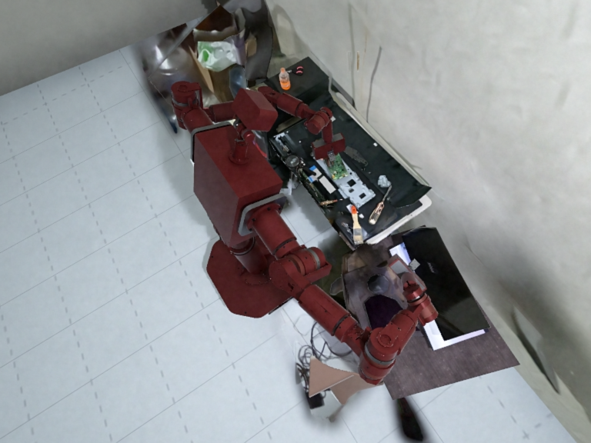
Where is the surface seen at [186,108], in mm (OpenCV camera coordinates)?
(-398, -413, 1186)

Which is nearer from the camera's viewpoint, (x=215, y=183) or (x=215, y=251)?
(x=215, y=183)

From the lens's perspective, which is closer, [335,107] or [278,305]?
[335,107]

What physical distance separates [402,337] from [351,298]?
2.231 feet

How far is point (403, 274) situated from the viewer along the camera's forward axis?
108.0 cm

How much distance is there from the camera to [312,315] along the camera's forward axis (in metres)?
0.835

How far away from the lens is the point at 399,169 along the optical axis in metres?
1.555

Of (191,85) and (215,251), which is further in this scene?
(215,251)

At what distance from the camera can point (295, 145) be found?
1.654 metres

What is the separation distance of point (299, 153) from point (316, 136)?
0.132 meters

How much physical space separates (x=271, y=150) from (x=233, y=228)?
3.149 feet

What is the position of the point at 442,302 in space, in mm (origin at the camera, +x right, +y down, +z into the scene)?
(602, 333, 1331)

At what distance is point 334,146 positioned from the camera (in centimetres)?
142.7

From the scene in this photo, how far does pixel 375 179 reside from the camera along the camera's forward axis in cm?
154.3

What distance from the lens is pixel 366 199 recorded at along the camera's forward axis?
1.504 m

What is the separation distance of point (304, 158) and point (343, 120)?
30.1cm

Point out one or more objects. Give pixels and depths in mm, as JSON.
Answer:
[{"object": "silvery metal plate", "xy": [355, 184], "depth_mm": 1536}, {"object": "dark grey computer mouse", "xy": [380, 287], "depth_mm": 1499}, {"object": "black tv back cover", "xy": [363, 142], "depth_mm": 1624}]

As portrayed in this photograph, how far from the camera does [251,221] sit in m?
1.008
